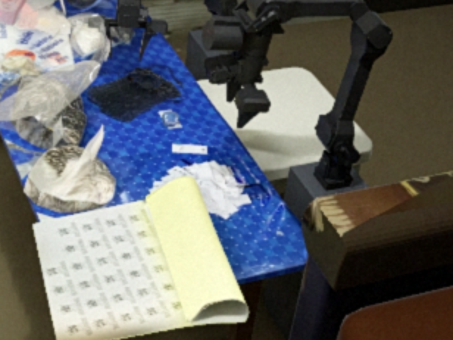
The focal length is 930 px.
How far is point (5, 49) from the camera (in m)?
2.400
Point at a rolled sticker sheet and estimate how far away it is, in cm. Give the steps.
Location: (125, 249)
Opposite edges: (45, 284), (222, 247)
Span in the image = sqrt((222 - 45)^2 + (284 - 247)^2) = 181 px
True span: about 34.4 cm
Depth = focal length * true span / span in the image = 930 * 34.4 / 181 = 176.8 cm
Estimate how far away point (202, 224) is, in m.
1.836
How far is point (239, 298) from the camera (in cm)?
169.8
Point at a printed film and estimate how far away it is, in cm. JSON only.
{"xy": [37, 21], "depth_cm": 245.9}
